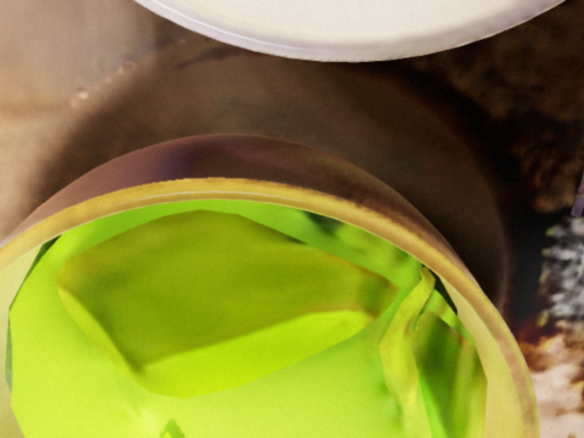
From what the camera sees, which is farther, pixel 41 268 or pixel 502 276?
pixel 502 276

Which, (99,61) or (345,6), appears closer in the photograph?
(345,6)

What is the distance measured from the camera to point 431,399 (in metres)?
0.165

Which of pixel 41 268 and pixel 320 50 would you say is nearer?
pixel 320 50

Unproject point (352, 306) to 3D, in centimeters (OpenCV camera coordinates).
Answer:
(1.1, 1.6, 15.8)

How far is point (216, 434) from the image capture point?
6.75 inches

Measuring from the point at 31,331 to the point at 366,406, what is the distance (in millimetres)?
66

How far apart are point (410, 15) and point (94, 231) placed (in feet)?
0.227

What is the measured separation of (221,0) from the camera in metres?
0.127

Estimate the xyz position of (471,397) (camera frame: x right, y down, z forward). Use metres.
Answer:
(0.034, 0.034, 0.166)

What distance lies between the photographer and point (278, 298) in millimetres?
155

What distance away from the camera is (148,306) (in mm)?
156

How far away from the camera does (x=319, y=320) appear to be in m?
0.159

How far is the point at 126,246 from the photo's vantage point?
15.1 cm

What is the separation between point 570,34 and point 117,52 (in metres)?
0.095

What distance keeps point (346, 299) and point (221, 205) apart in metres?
0.028

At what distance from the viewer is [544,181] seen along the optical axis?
7.78 inches
